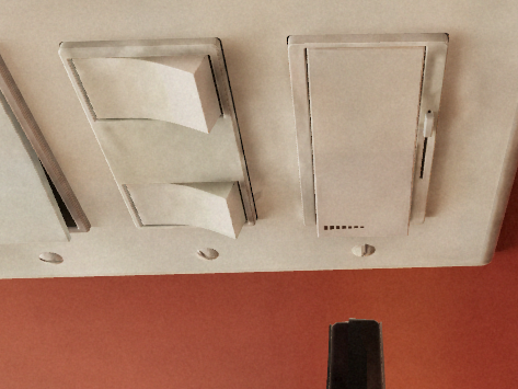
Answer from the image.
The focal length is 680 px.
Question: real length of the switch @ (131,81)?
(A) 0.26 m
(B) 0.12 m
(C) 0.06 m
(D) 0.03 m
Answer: D

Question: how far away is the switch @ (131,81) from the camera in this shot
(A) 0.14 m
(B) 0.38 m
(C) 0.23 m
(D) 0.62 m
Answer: A

